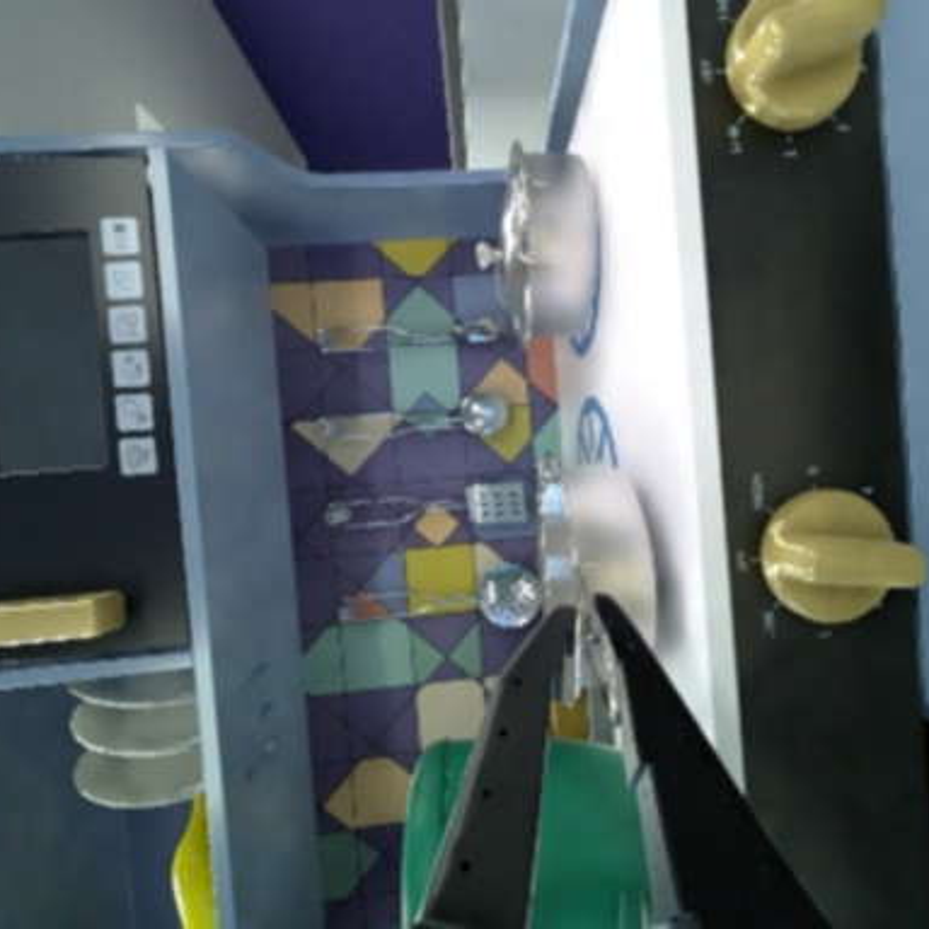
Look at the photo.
I want to know the distance between the gripper fingertips and the silver pot lid near 516,301. In millimetres, please.

169mm.

What is the projected distance from the fingertips to the silver pot near 572,228 along the approach direction in millimetres?

160mm.

In gripper-forward terms, how far away is the silver ladle near 477,412 from the tips in millimetres?

214mm.

Is the silver pot near 572,228 found on the right side of the jaws from the camera's view?

Yes.

how far left-right is the silver slotted spatula near 492,501 relative to the hand
In millimetres, please.

Left by 25mm.

Along the approach axis only, how far from the fingertips to the stove knob near 843,535 in millimetres?

21mm.

In gripper-forward terms, how far away is the microwave door near 22,327 from the tips in millimetres?

162mm.

What's the remaining forward stroke to the silver slotted spatula near 492,501 in millimetres?

172mm.

